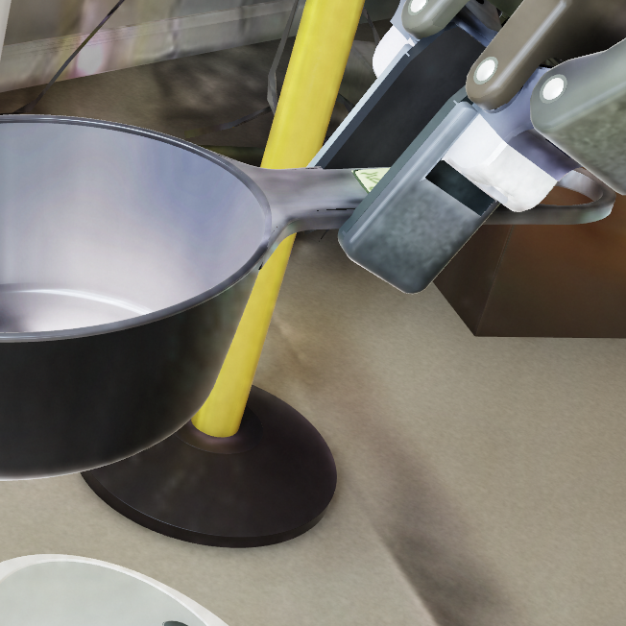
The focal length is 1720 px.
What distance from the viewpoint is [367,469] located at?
91.49 inches

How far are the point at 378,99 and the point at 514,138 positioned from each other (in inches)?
1.56

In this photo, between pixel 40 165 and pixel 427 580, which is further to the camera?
pixel 427 580

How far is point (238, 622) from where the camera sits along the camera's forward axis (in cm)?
198.9

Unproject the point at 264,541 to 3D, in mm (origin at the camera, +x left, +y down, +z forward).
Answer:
(60, 282, 2119)

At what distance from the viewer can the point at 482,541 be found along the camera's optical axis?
2.249m

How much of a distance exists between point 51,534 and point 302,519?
0.318 m

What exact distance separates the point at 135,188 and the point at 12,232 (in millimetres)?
28

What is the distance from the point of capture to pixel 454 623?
6.846ft

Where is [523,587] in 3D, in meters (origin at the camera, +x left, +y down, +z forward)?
(-0.267, 0.347, 2.185)

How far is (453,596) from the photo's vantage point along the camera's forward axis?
6.994 feet

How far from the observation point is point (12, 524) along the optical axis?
203.8 cm

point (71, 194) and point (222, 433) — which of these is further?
point (222, 433)

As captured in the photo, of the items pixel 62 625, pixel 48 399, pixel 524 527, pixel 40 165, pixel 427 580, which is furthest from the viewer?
pixel 524 527

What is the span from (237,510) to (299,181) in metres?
1.796

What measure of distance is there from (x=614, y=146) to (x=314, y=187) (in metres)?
0.066

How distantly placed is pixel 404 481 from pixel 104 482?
1.420 feet

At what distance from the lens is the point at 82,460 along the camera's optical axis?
1.027 ft

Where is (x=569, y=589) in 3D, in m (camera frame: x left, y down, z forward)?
(-0.329, 0.353, 2.206)

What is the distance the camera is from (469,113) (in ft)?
1.060

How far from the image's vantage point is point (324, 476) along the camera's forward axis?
7.321ft

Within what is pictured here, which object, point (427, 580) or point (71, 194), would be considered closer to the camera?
point (71, 194)

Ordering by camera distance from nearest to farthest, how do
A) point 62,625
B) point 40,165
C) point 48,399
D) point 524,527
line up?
point 48,399
point 40,165
point 62,625
point 524,527
